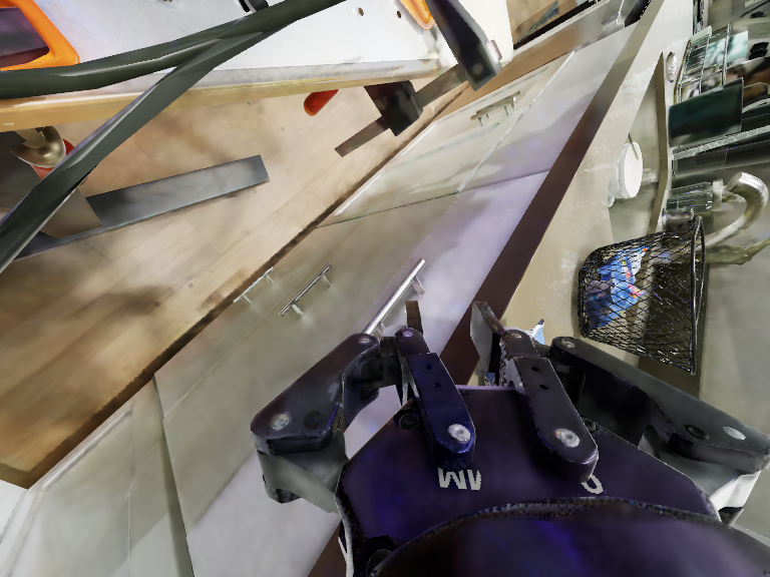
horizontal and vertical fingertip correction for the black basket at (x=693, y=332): right: 27.2 cm, down: 6.7 cm
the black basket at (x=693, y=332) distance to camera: 29.1 cm
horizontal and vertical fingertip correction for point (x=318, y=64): left: 7.7 cm, up: 14.2 cm
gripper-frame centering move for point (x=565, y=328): right: 19.1 cm, down: 10.2 cm
